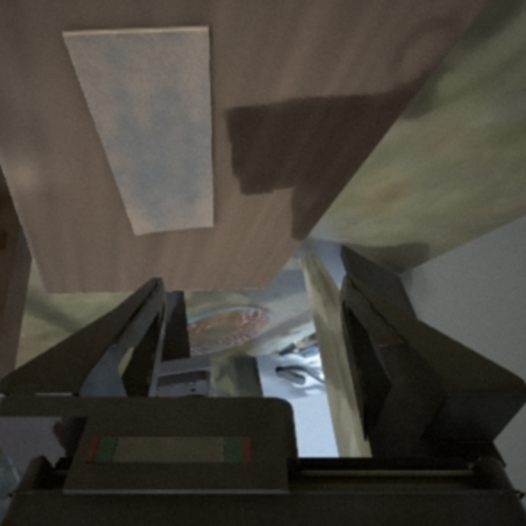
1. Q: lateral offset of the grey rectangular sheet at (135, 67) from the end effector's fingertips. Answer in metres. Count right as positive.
-0.057
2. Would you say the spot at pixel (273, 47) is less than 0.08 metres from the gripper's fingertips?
no
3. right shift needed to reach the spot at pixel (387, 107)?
yes
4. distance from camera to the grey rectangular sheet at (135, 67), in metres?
0.172
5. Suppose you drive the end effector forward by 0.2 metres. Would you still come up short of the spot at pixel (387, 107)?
no
